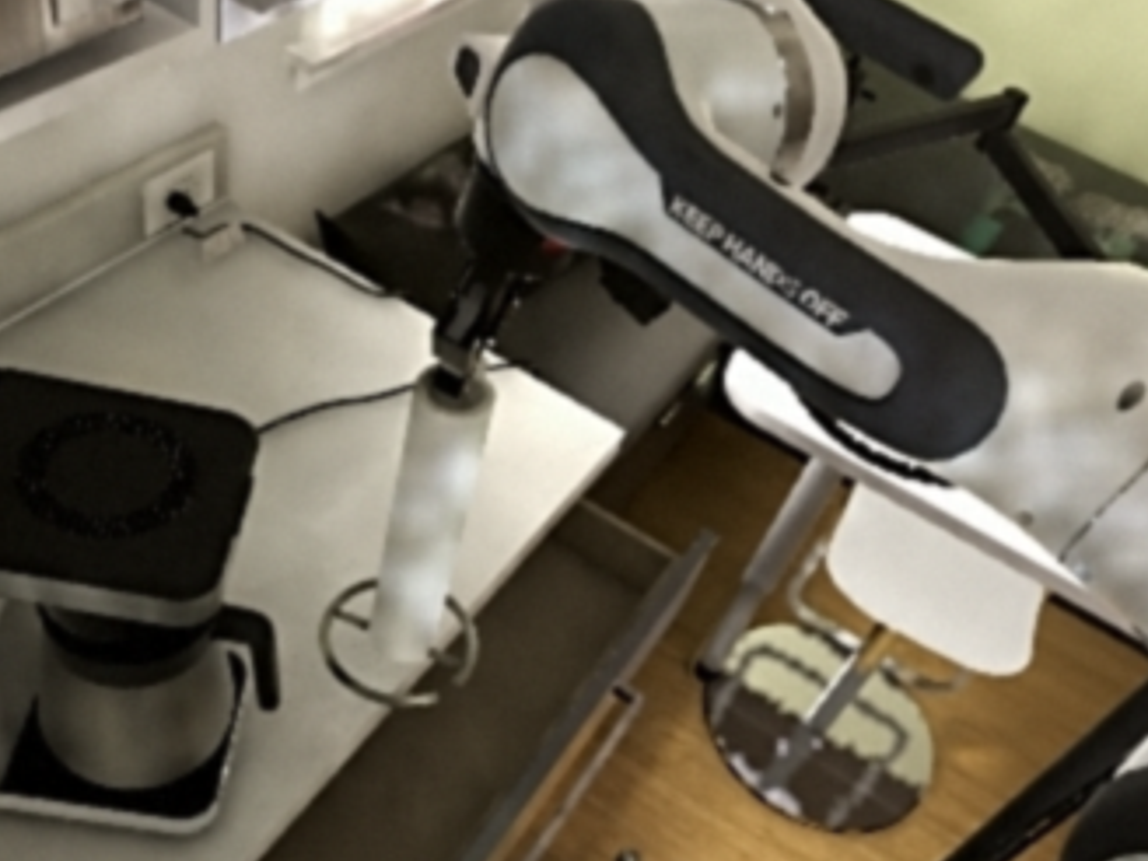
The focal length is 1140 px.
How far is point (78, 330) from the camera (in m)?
1.318
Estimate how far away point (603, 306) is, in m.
2.204
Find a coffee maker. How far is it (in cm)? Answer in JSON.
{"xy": [117, 747], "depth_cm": 87.9}
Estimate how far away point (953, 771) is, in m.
2.341
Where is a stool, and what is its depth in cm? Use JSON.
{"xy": [852, 736], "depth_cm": 232.5}
